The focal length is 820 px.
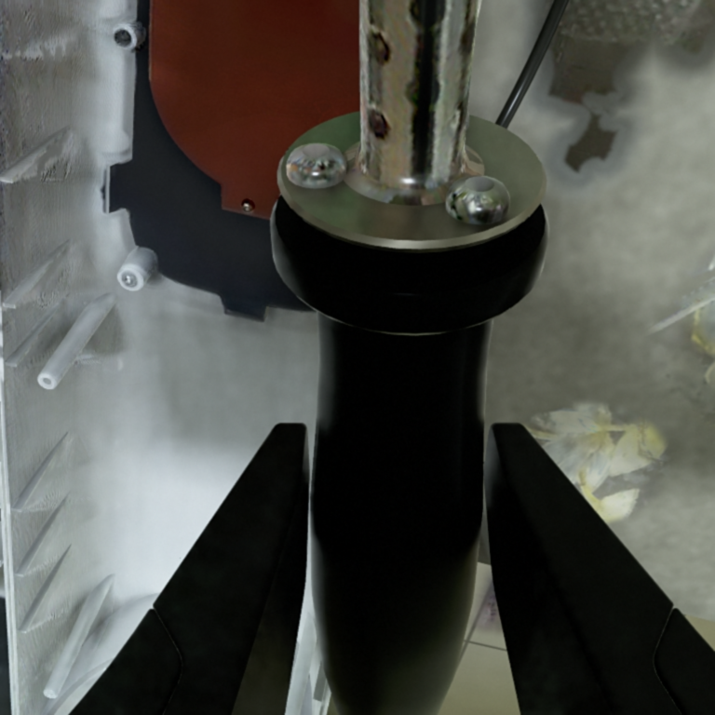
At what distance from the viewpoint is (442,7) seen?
2.40 inches

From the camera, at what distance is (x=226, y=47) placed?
0.201m

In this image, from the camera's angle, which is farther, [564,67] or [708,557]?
[708,557]

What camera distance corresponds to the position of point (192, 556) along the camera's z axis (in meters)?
0.085

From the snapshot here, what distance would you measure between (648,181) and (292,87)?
9.9 centimetres

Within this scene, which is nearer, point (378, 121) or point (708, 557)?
point (378, 121)

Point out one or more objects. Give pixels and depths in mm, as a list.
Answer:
- soldering iron (374,253): 70 mm

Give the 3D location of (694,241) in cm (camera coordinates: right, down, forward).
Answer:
(9.5, -3.3, 23.4)

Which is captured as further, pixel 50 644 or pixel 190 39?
pixel 50 644

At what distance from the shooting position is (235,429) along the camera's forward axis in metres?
0.299

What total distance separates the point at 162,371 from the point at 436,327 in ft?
0.733

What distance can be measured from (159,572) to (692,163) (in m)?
0.260

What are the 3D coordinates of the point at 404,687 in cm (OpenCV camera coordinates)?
(0.7, 4.8, 11.9)

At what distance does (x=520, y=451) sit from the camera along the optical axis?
10.1cm

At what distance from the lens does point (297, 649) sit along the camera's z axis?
1.143ft

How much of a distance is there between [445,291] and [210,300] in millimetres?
205

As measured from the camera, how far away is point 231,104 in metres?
0.210

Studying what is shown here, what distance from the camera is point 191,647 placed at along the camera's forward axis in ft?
0.245
